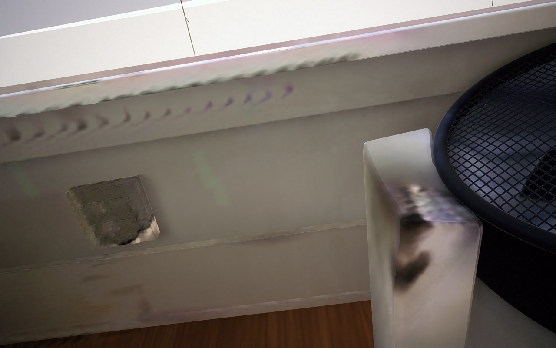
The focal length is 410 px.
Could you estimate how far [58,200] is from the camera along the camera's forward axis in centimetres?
65.7

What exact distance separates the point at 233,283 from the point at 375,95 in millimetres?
419

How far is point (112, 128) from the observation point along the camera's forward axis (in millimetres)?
553

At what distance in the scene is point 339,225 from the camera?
2.225 ft

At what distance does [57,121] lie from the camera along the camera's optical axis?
0.547m

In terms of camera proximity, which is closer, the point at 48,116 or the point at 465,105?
the point at 465,105

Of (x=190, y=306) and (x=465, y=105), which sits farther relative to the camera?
(x=190, y=306)

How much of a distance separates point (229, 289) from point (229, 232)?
0.124 m

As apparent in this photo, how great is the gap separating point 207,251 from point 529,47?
555 mm

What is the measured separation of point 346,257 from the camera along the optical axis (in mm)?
710

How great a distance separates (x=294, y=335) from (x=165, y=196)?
0.331 m

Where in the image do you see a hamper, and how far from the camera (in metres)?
(504, 299), 0.356 metres

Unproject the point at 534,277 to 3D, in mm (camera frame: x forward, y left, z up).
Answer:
(307, -194, -78)

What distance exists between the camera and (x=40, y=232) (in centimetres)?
68.7

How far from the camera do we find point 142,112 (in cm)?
54.3

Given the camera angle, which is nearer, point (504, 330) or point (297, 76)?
point (504, 330)

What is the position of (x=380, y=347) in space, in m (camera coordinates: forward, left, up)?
(0.541, -0.136, -0.230)

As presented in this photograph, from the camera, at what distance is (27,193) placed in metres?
0.649
